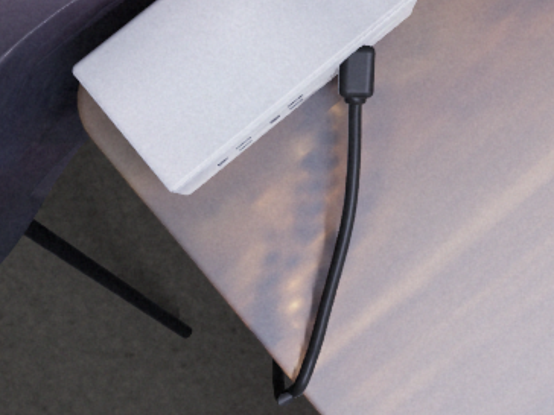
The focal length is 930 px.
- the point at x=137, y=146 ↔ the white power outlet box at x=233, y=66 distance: 5 cm
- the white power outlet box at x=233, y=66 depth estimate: 40 cm
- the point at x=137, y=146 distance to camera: 40 cm
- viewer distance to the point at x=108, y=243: 132 cm
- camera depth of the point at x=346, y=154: 45 cm
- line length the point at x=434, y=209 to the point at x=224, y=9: 14 cm
